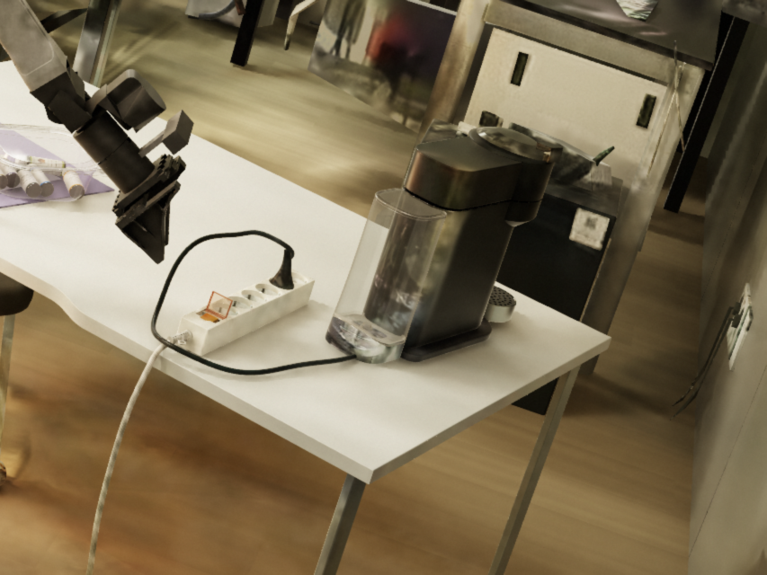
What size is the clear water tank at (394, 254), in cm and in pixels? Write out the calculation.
True span ≈ 20.5 cm
Endpoints: (366, 335), (414, 198)
Apparent span = sqrt((414 - 366)^2 + (335 - 198)^2) = 145 px
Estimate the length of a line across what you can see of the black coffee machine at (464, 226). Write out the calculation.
True span ≈ 37.8 cm
Endpoints: (400, 357), (512, 129)
Apparent span = sqrt((512 - 400)^2 + (357 - 129)^2) = 254 px
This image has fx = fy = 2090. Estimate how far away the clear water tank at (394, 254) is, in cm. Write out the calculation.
Depth = focal length * true span / apparent span = 2090 * 20.5 / 145 = 295.5 cm
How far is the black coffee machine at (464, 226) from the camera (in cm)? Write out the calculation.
Depth = focal length * true span / apparent span = 2090 * 37.8 / 254 = 311.0 cm
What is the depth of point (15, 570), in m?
3.630
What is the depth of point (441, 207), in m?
2.952
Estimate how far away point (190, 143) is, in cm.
363.0
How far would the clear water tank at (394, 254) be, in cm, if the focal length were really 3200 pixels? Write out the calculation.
Depth = focal length * true span / apparent span = 3200 * 20.5 / 145 = 452.4 cm
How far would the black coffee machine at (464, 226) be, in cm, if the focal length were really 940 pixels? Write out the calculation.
Depth = focal length * true span / apparent span = 940 * 37.8 / 254 = 139.9 cm
